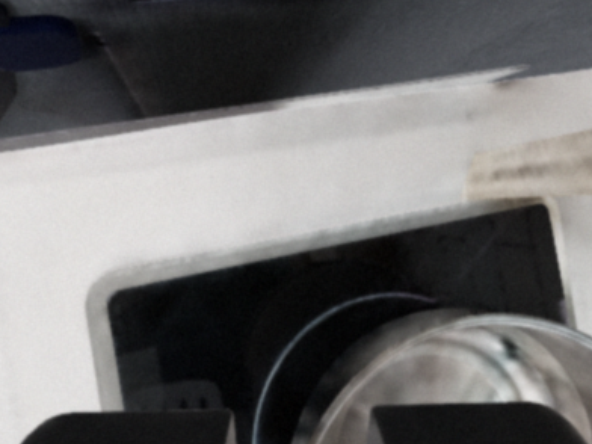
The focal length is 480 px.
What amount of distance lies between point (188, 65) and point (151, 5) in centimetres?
12.0

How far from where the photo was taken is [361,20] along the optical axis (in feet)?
1.085

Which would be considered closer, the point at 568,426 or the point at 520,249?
the point at 568,426

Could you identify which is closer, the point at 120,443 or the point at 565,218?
the point at 120,443

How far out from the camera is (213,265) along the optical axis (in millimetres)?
179

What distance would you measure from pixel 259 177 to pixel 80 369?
95 millimetres

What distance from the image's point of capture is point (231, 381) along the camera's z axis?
18.2 centimetres

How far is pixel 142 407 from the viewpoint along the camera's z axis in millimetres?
176

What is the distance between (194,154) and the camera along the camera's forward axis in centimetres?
18.0

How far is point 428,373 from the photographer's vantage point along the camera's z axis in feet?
0.576

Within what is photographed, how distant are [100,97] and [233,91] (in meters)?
0.131

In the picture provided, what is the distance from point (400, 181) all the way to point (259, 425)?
0.110 m

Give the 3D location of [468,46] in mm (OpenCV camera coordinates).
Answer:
(173, -177, 463)

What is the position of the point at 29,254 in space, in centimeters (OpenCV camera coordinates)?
(-9.5, 1.1, 17.1)

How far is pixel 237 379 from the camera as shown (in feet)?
0.600

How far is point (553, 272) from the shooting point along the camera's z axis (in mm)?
208

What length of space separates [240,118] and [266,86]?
32.2cm

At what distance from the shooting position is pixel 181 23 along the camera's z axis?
0.280 m

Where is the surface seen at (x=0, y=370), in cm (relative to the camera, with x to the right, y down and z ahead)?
(-10.4, 5.2, 17.1)

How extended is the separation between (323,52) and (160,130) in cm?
25.5
